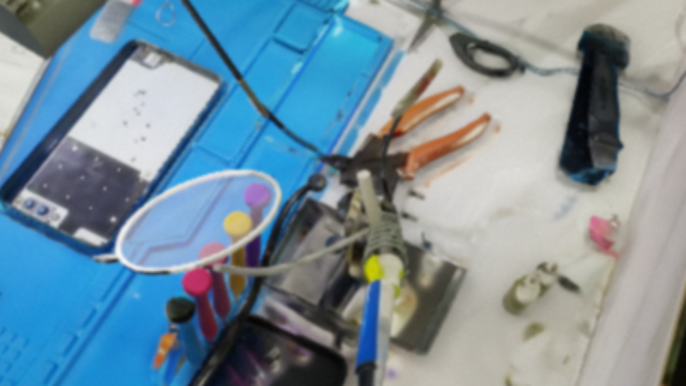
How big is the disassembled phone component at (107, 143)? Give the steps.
Real size: about 15.4 cm
Endpoints: (47, 228), (172, 53)
Size in the image = sqrt((172 - 47)^2 + (228 - 53)^2) = 215 px
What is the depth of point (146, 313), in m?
0.52
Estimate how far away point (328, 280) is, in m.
0.55
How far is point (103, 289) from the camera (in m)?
0.52
